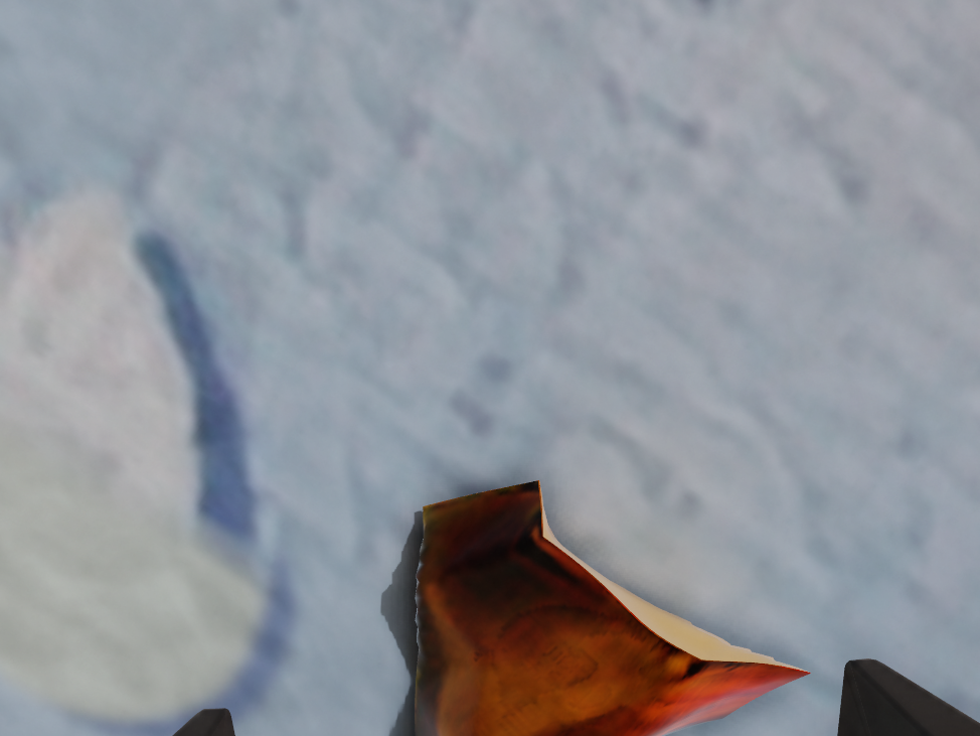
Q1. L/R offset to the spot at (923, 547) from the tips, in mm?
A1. Right 59mm

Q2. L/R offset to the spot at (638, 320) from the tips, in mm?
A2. Right 18mm

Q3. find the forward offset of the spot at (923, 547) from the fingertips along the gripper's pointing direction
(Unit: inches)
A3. 1.6in

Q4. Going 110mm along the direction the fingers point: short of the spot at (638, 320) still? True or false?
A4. False

